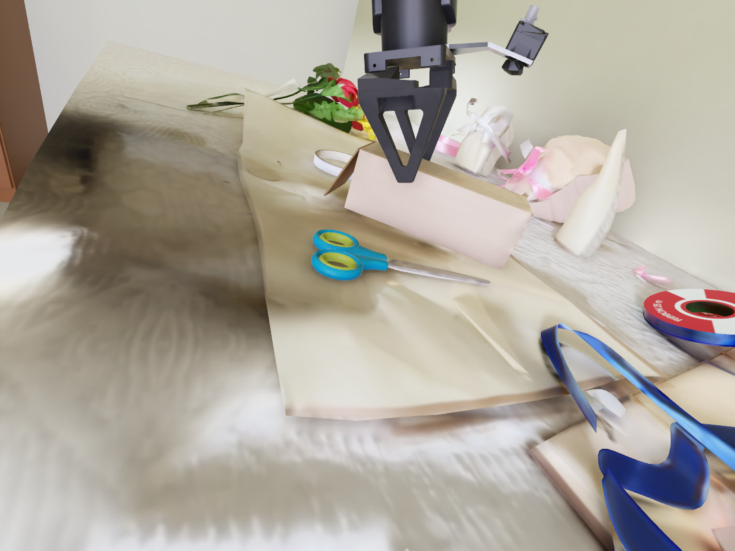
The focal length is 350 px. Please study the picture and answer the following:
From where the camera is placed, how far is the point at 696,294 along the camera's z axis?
353mm

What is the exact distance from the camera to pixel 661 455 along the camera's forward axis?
197 millimetres

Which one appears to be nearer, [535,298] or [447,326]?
[447,326]

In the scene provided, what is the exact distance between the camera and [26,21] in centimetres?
140.3

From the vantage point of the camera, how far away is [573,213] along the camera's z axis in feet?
1.561

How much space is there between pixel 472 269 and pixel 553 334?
0.105 m

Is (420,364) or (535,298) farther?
(535,298)

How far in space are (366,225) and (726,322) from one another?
12.84 inches

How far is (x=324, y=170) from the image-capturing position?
0.448 meters

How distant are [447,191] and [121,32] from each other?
193.0 cm

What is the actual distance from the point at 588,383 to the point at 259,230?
0.254 metres

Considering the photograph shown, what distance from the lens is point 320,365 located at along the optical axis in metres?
0.176

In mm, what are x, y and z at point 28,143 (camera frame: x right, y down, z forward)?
(-1417, -552, 1471)

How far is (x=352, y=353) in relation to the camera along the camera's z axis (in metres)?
0.190

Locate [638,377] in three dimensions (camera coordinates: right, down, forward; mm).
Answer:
(172, 65, 223)

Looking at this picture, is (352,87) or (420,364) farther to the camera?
(352,87)

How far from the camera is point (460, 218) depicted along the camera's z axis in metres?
0.335
